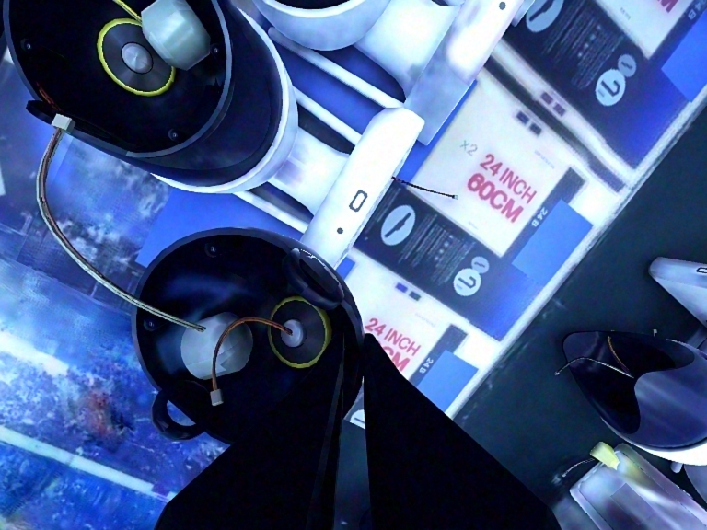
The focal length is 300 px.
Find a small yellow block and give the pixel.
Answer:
(597, 451)

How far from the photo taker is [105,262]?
0.285 metres

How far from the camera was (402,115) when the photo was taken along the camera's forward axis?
0.149 m

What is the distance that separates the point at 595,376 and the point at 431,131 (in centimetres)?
32.4

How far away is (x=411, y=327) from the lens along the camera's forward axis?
1.092 feet

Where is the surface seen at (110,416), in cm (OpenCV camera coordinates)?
(-26.0, 16.1, 32.5)

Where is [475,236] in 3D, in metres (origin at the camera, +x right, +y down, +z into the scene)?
(0.126, -0.029, 0.314)

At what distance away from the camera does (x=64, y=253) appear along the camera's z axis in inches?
11.02

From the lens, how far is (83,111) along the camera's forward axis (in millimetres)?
150

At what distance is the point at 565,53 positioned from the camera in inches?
10.97

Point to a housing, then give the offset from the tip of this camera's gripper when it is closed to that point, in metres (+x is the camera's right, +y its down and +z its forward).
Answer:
[280,159], offset (-0.052, -0.105, 0.100)

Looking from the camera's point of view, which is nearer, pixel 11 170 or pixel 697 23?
pixel 11 170

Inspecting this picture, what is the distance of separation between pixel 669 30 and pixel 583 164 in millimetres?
134

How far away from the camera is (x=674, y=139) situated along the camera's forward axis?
1.013ft

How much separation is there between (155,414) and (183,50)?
0.513 ft

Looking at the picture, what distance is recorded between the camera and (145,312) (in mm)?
119

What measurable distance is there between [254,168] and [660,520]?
0.568m

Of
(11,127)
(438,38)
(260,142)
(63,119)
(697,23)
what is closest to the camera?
(63,119)

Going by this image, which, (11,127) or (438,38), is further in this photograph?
(11,127)
